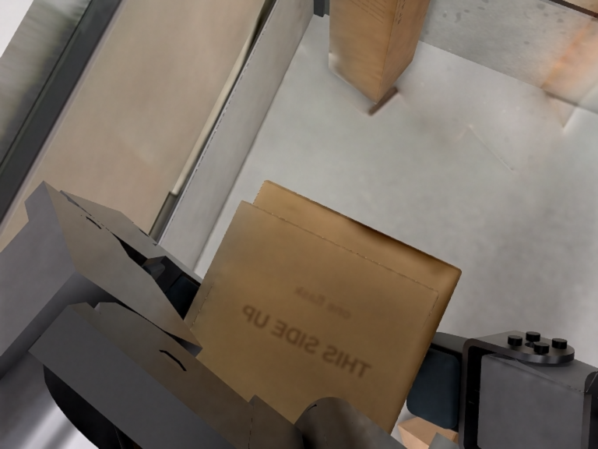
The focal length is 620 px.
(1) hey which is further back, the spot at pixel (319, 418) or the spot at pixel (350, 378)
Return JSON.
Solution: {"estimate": "spot at pixel (350, 378)"}
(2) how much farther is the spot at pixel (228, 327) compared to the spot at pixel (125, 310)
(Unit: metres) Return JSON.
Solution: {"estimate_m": 0.100}
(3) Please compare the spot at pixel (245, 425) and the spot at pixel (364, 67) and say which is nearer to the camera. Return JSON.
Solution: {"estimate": "spot at pixel (245, 425)"}
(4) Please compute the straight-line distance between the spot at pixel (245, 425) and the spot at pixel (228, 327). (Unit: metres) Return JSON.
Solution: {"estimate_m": 0.107}
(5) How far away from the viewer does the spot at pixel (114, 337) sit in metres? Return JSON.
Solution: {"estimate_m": 0.061}
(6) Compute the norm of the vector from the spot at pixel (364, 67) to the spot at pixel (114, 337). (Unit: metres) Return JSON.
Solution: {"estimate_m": 0.542}
